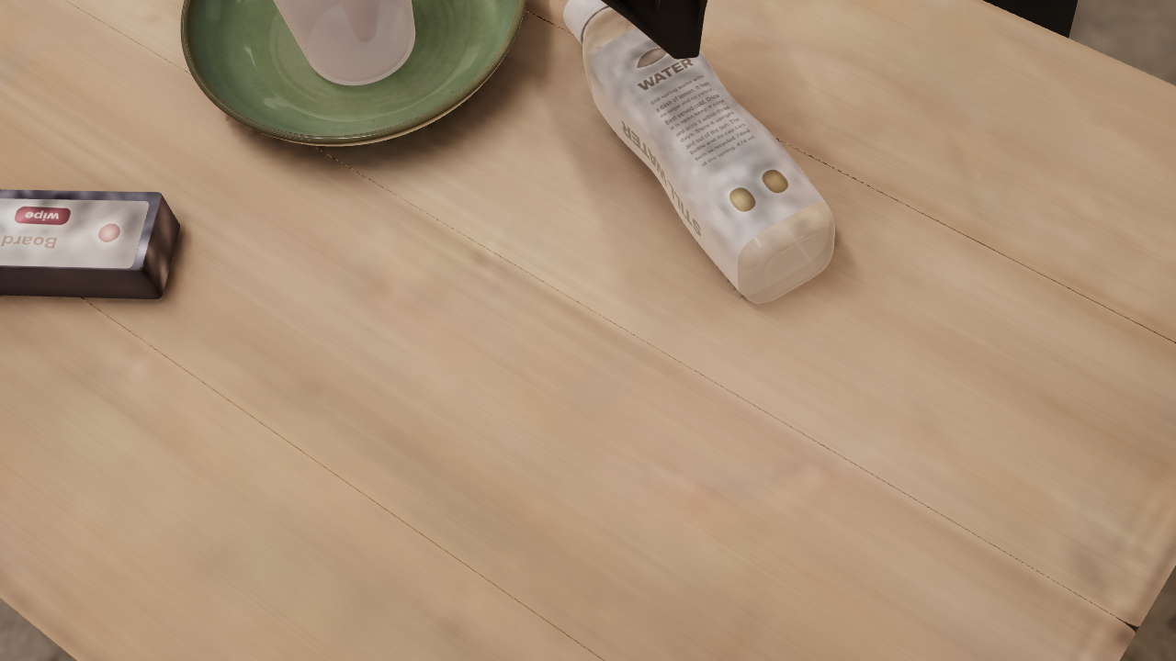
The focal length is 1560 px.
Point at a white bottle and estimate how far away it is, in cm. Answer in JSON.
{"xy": [752, 237], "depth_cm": 77.8}
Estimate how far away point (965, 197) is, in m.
0.843
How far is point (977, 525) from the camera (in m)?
0.751
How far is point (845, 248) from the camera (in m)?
0.835
